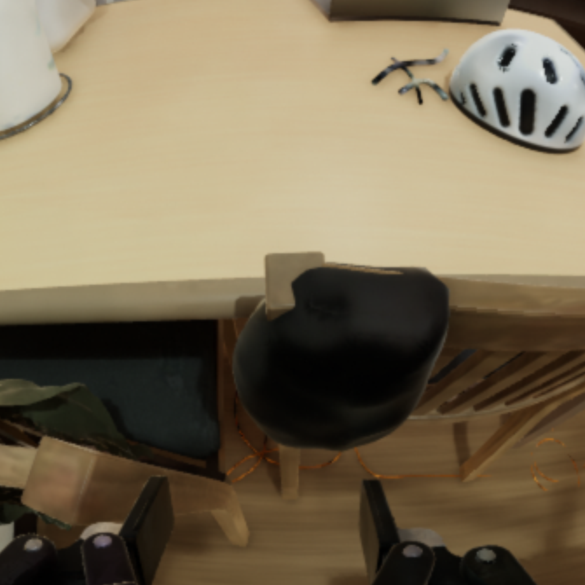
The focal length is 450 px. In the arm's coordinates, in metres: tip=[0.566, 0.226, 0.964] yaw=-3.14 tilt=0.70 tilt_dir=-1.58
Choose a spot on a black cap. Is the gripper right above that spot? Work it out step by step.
Black cap: pixel (386, 323)
Where the gripper would land: (285, 543)
Offset right in the picture ~ 0.055 m
Offset up in the picture ~ 0.085 m
Picture right, in the arm's axes = (cos(yaw), sin(yaw)) = (cos(-3.14), sin(-3.14)) = (-1.000, -0.002)
Picture up, in the arm's axes = (-sin(yaw), cos(yaw)) = (0.002, -1.000)
Move = offset right * picture right + offset up * picture up = 0.055 * (-1.000, -0.002) + 0.085 * (0.002, -1.000) = (-0.055, -0.085) m
New position = tip + move = (0.566, 0.226) + (-0.055, -0.085) = (0.511, 0.141) m
Distance to move = sqrt((-0.055)**2 + (-0.085)**2) = 0.101 m
Lined up (within 0.02 m)? 0.101 >= 0.02, so no
